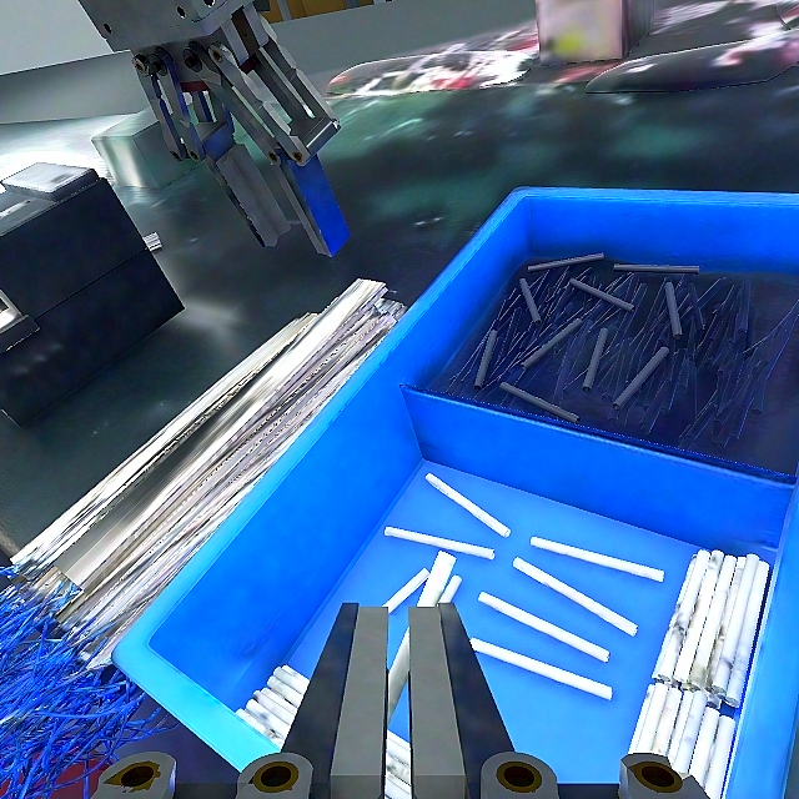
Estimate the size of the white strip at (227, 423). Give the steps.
Physical span ≈ 26.1 cm
Endpoints: (68, 577), (374, 281)
Apparent span = √((374 − 68)² + (577 − 281)²) = 426 px
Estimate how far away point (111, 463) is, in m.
0.45
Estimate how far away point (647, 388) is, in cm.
29.5
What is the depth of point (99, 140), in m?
0.93
